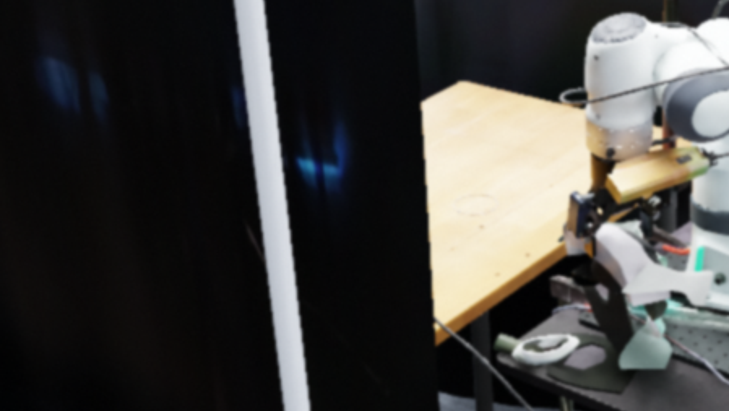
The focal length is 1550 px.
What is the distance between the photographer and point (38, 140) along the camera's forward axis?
6.946 feet

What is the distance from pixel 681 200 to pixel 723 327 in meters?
0.920

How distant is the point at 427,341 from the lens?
1.827m

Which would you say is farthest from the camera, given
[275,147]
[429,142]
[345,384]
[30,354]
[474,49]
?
[474,49]

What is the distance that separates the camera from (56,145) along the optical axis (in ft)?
6.877

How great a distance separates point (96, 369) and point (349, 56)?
0.772 metres

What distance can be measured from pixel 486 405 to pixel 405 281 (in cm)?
174.9

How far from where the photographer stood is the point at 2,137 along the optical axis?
2167 mm

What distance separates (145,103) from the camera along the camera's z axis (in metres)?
1.924

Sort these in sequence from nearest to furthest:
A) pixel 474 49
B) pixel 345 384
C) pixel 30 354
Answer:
pixel 345 384
pixel 30 354
pixel 474 49

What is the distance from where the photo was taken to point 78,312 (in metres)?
2.220

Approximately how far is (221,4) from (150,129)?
9.46 inches

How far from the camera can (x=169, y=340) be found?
2087mm

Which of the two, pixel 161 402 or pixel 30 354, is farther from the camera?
pixel 30 354

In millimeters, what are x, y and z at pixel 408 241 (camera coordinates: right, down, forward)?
(50, 41, 1778)

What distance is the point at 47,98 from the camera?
206.6 centimetres

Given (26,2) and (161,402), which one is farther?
(161,402)

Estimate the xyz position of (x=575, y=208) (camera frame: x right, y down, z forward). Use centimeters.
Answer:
(28.5, 0.4, 209.7)

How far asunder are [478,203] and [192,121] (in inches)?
37.56

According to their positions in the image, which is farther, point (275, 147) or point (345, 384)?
point (345, 384)

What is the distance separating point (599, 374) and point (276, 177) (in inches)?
28.99

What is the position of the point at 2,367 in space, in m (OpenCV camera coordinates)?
(-0.562, 0.252, 2.418)

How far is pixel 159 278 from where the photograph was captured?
204.6 centimetres
